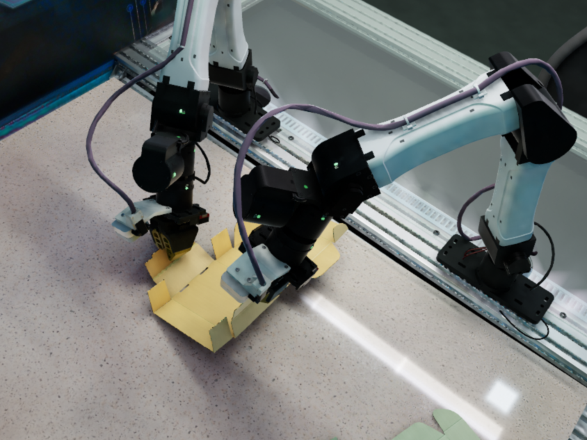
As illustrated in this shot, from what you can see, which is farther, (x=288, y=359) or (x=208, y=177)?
(x=208, y=177)

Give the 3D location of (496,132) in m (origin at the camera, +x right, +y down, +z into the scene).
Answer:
(0.238, -0.103, 0.723)

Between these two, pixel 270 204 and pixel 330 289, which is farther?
pixel 330 289

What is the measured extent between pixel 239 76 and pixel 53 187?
392 mm

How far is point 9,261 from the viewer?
1.039 m

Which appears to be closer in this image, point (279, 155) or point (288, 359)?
point (288, 359)

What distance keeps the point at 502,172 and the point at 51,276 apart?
719 millimetres

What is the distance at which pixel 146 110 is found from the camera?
4.220 ft

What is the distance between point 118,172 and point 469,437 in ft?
2.496

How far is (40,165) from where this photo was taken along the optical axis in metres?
1.173

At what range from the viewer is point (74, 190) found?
114.1 cm

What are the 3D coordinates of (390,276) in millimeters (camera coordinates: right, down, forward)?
(168, 97, 1074)

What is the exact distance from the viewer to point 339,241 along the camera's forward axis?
1.113 meters

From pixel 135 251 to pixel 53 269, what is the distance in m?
0.130

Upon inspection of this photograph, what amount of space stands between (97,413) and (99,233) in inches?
12.64

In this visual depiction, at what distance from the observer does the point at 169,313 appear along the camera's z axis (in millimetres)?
986

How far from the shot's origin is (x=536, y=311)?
3.363ft

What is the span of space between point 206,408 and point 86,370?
18.8 centimetres

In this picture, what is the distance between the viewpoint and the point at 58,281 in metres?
1.021

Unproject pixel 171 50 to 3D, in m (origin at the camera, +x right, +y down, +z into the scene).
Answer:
(-0.176, -0.245, 0.908)

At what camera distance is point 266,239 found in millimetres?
845

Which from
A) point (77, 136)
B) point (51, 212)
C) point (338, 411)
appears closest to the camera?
point (338, 411)

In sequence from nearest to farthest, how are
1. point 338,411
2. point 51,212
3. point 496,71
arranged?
point 496,71 < point 338,411 < point 51,212
